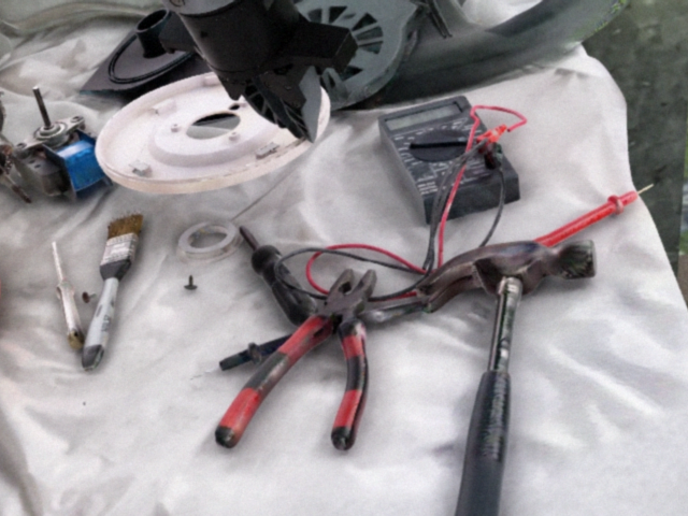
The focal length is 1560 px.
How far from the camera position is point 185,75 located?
1302 mm

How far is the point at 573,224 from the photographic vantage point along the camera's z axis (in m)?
1.029

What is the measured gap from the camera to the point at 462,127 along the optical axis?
44.83 inches

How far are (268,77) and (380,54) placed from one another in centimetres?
25.2

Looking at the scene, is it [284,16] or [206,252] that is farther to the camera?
[206,252]

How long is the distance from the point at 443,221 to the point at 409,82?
0.241m

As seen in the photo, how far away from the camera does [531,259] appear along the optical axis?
979 mm

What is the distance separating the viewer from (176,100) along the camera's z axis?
118.2cm

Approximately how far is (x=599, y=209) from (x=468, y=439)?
242mm

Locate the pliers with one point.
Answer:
[343, 423]

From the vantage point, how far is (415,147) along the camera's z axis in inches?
44.15

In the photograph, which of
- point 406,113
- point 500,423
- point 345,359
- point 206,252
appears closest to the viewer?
point 500,423

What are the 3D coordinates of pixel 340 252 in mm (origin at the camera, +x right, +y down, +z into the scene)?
(-3, -4, 1053)

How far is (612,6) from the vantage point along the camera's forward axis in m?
1.294

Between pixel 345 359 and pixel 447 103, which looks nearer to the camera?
pixel 345 359

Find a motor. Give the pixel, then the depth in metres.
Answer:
(67, 157), 1.202 metres

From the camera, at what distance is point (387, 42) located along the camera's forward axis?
1.249 metres

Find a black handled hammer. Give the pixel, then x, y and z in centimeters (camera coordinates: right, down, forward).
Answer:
(493, 400), at (8.4, 8.0, 88.1)

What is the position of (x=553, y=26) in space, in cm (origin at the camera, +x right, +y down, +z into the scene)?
(16.9, -18.7, 126.2)

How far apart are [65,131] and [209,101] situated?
5.68 inches
